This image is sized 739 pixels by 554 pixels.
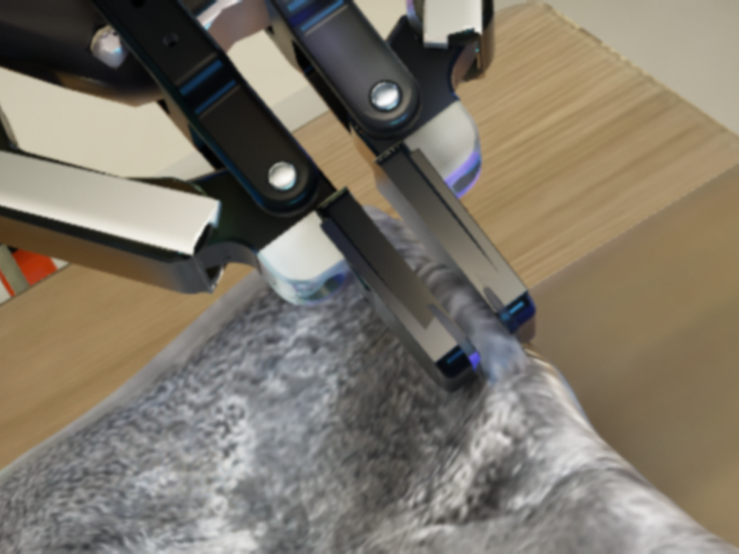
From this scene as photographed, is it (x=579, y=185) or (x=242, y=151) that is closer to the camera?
(x=242, y=151)

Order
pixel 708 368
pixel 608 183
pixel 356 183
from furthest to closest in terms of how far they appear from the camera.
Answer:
1. pixel 356 183
2. pixel 608 183
3. pixel 708 368

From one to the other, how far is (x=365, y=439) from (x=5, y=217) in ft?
0.247

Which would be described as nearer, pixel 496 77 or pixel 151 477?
pixel 151 477

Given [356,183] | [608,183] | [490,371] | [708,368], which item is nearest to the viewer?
[490,371]

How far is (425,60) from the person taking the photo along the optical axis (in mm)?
537

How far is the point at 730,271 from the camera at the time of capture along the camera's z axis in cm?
58.3

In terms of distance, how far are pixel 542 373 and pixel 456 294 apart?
0.020 metres

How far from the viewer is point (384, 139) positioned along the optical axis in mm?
534

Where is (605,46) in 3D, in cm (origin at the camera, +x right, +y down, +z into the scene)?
(7.4, -7.2, 97.6)

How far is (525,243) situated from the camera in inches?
35.21

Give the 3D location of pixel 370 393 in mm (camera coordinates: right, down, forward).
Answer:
(0, 21, 558)

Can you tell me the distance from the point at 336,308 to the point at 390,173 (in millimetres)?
55

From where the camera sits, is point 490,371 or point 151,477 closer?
point 490,371

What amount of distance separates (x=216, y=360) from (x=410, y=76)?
0.081 meters

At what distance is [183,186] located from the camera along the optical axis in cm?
52.9

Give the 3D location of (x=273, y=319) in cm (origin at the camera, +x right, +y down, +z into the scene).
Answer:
(-1.8, 0.8, 58.4)

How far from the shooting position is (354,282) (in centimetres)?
54.2

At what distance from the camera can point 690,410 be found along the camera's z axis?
0.552 metres

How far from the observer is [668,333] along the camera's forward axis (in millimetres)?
575

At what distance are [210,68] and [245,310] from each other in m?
0.073

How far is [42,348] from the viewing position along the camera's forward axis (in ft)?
3.178

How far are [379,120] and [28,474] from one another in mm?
106
